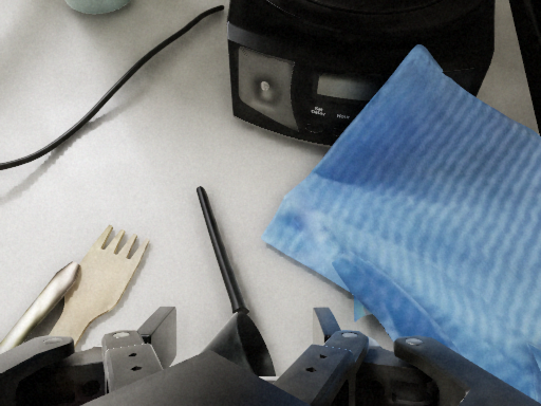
Is the wooden fork or the black power cord nearer my end effector?
The wooden fork
Does the surface at (533, 117) appear on the left or right relative to the tool tip?
Right
How close are the fingertips to the surface at (28, 188), distance-wise in centimetres?
~15.6 centimeters
Tool tip moves 19 centimeters along its heading. Still short of the surface at (533, 117) afterwards?
No
how much the gripper must go left-right, up-down and front-back for touching the surface at (256, 337) in centimetres?
0.4 centimeters to the right, 0.9 centimeters down, 1.4 centimeters forward
I'm the arm. In my wrist camera, how far is the surface at (533, 117) above or below where I'm pointing in centimetres?
10.8 centimeters up
